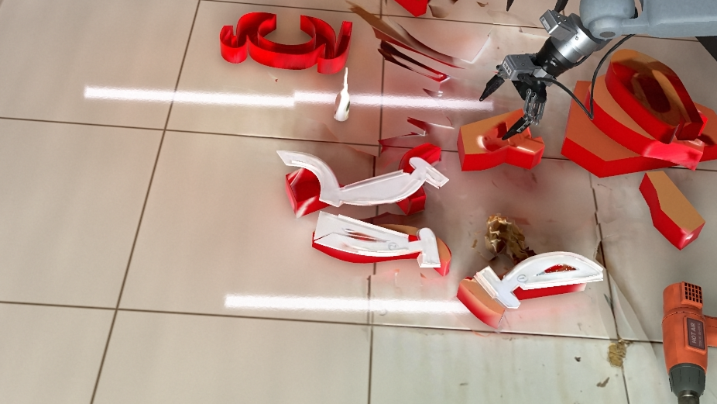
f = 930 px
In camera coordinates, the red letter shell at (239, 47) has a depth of 1.91 meters.
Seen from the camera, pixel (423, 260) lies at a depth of 1.56 meters.
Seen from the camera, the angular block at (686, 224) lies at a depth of 1.65 meters.
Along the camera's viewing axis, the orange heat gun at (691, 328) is 1.46 meters out.
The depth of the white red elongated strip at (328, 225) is 1.60 meters.
